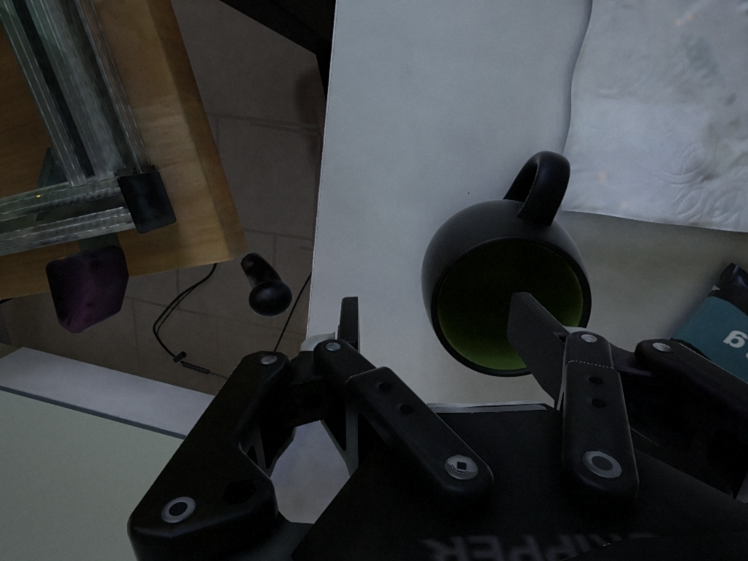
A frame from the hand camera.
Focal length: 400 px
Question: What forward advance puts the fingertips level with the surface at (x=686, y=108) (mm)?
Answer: 132 mm

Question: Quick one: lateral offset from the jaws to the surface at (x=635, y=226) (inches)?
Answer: right 7.1 in

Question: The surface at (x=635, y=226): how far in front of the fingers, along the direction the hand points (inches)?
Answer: 5.4 in

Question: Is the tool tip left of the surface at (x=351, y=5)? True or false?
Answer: false

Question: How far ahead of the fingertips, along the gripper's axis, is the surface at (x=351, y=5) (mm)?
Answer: 180 mm

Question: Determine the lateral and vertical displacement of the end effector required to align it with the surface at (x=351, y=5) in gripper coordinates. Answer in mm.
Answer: left 34 mm, up 153 mm

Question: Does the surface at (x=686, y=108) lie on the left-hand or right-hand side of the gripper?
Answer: right

